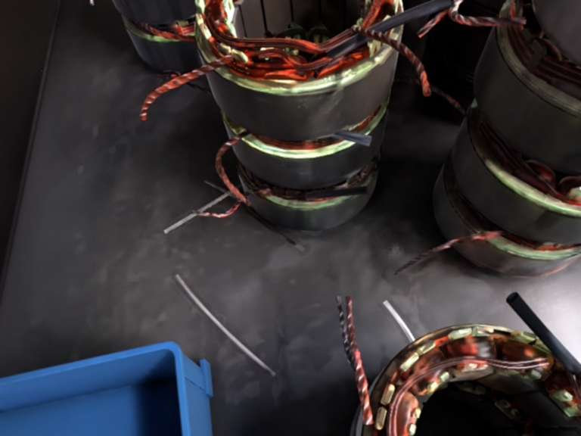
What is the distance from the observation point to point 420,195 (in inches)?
14.10

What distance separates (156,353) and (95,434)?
9.5 centimetres

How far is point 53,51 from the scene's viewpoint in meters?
0.48

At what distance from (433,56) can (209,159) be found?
225 millimetres

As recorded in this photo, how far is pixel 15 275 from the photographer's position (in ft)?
1.16

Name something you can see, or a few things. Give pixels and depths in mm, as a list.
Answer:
- copper wound stator [405, 390]: 185 mm

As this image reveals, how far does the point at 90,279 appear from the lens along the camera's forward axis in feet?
1.14

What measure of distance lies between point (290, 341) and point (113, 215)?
197 millimetres

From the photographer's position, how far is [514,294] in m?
0.18

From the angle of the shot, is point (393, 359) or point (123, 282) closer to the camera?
point (393, 359)

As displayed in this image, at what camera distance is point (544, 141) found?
0.694 ft

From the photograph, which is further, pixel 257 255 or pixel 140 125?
pixel 140 125

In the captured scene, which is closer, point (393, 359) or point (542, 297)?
point (393, 359)

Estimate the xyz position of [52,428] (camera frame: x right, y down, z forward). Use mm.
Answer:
(-170, 150, 295)

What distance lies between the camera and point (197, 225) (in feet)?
1.19

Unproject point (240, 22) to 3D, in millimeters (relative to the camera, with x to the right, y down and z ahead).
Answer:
(-31, -121, 255)

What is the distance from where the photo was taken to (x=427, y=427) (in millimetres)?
278

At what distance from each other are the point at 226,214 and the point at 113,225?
0.12m
